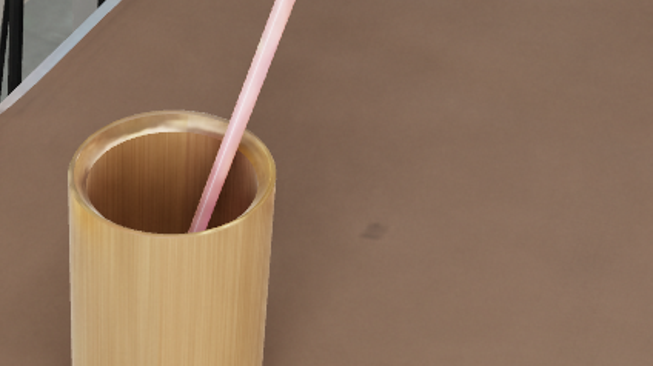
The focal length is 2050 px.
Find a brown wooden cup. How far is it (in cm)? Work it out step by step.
Location: (150, 299)
Opposite edges: (70, 289), (267, 289)
Apparent size = 267 - 70 = 197 px
Real size: about 7.8 cm
Distance = focal length * real size / apparent size = 2050 * 7.8 / 197 = 81.2 cm
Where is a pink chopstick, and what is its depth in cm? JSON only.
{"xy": [251, 83], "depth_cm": 82.3}
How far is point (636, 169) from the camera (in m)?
1.06
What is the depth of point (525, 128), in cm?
108.1
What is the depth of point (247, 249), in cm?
80.4
